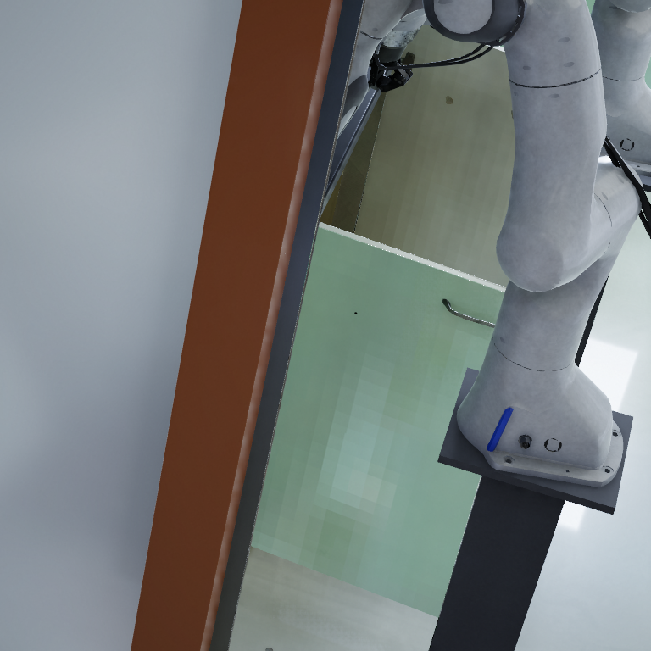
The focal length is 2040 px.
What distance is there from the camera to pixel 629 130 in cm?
325.4

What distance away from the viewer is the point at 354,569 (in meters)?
3.470

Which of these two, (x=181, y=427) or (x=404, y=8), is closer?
(x=181, y=427)

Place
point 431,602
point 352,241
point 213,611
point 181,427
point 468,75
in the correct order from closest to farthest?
point 181,427, point 213,611, point 352,241, point 431,602, point 468,75

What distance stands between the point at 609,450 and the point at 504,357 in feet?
0.709

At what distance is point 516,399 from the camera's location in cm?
260.1

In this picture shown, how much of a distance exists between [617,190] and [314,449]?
3.308ft

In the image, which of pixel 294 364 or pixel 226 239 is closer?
pixel 226 239

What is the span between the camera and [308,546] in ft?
11.410

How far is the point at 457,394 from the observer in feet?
10.498

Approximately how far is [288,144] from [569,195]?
0.595m

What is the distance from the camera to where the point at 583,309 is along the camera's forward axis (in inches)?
100.28

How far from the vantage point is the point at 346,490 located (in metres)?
3.382

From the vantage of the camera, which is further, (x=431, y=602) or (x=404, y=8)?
(x=431, y=602)

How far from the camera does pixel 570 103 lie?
238.8 cm

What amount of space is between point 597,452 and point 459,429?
0.183 meters

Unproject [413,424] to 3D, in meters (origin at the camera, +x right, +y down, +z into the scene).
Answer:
(0.140, 0.158, 3.261)

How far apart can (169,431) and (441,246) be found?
6.053 ft

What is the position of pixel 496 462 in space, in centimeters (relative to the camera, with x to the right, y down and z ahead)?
(22.0, 17.6, 262.8)

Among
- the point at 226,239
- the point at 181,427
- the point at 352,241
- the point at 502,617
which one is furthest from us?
the point at 352,241

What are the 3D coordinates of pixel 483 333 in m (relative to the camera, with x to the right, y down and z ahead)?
(0.242, 0.012, 3.121)

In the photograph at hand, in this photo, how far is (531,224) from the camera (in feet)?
7.896

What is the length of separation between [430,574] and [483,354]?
46.9 cm
